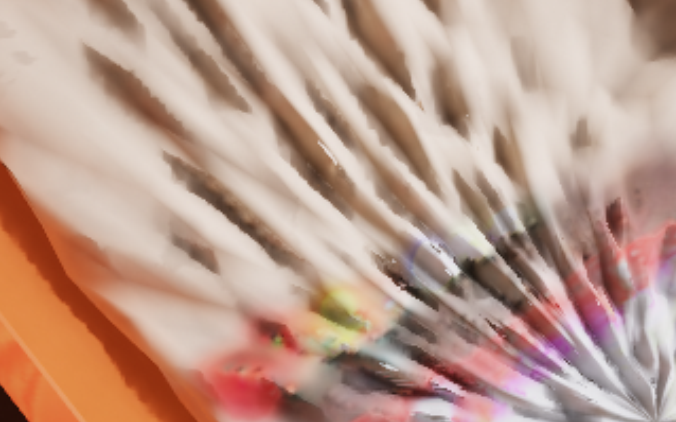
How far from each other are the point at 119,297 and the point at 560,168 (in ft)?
0.643

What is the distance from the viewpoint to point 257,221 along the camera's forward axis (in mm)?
260

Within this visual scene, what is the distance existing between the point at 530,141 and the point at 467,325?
85mm

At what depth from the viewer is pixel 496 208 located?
0.248 metres

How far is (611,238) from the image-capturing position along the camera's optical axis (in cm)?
23.1

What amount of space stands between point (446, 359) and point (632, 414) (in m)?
0.082

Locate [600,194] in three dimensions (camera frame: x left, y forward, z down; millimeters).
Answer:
(-113, 241, -7)

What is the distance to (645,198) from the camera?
24.3cm

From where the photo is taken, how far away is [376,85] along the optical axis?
10.67 inches

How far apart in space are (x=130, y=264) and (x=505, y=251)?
15.6 cm

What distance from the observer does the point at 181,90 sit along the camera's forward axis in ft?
0.936

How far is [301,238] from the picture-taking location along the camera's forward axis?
10.00 inches

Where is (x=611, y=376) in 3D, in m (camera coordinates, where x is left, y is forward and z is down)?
(-0.113, 0.220, 0.068)

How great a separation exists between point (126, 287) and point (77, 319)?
0.093ft

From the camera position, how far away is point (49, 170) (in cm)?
28.3

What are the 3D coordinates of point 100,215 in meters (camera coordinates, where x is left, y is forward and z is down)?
(0.094, 0.271, 0.005)

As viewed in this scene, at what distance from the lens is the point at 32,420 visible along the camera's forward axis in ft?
0.709

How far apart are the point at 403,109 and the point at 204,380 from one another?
0.139 meters
